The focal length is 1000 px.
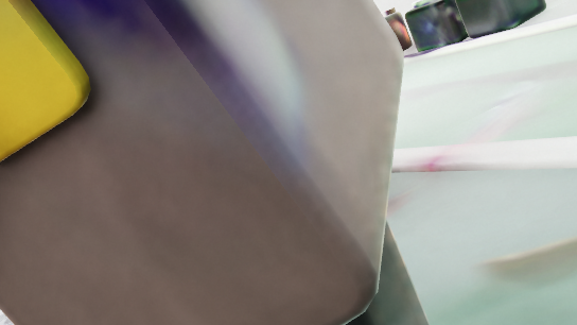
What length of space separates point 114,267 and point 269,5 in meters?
0.047

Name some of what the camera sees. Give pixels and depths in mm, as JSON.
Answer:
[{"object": "black block", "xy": [501, 12], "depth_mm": 1459}]

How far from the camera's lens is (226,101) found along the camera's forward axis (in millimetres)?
131

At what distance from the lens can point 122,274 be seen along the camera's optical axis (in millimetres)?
147

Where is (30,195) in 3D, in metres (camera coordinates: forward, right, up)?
(0.143, -0.037, -0.005)

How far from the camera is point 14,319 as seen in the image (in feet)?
0.506

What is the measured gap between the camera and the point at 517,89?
95.0 cm

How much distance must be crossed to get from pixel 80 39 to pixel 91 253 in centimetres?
3.3

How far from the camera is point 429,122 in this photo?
97.1 cm

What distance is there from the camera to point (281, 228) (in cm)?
13.9

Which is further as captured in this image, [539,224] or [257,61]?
[539,224]

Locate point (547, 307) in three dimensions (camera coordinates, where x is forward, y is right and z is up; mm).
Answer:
(403, 105, -59)

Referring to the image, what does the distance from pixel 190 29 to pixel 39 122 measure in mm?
24

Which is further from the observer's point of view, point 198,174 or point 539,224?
point 539,224

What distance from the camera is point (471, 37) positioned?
1.533m

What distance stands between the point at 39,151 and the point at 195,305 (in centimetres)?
3.2

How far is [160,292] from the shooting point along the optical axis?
0.484 ft
